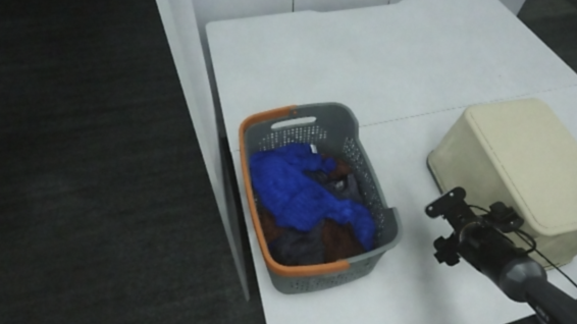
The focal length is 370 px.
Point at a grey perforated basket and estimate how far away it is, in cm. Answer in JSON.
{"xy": [341, 117], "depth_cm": 87.9}
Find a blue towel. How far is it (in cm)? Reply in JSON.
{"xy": [279, 189], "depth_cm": 83.6}
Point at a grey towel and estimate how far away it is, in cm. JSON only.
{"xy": [336, 190], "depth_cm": 86.2}
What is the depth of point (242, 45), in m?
1.275
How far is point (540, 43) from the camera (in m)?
1.376
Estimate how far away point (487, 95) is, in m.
1.188
